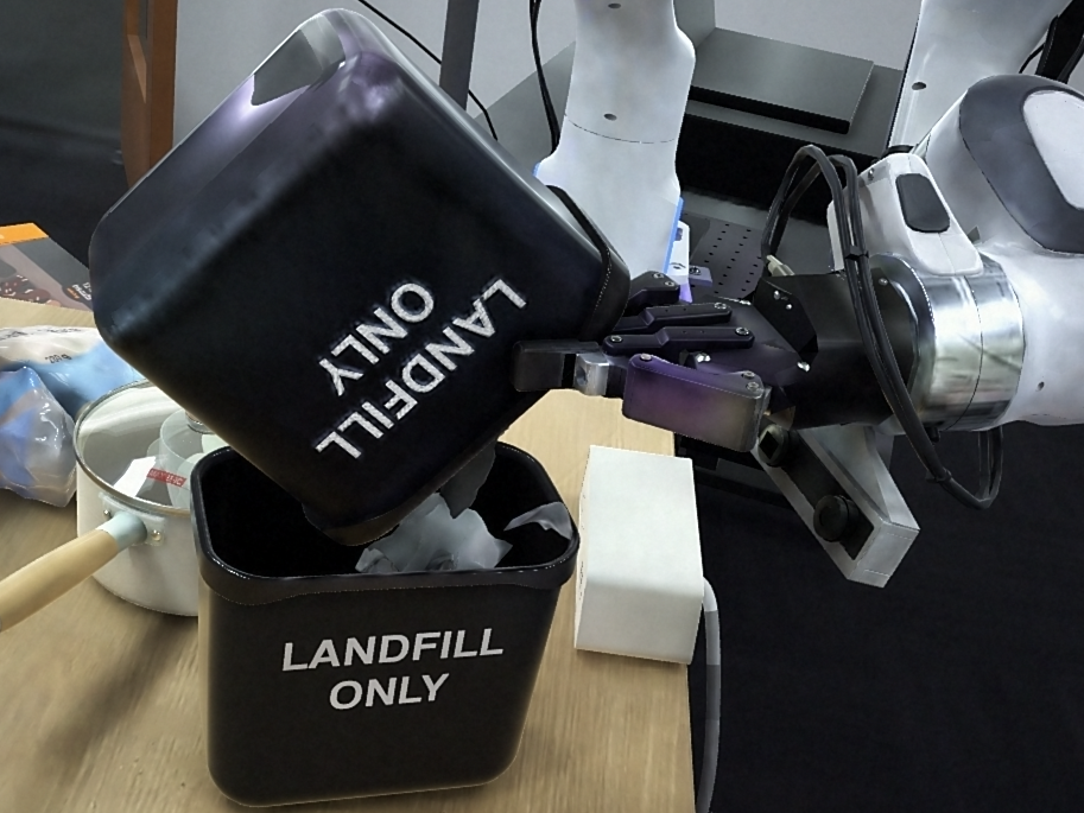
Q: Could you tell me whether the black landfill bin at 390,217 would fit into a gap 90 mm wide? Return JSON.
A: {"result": false}
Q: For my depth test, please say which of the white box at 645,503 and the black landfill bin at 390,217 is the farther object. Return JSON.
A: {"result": "white box"}
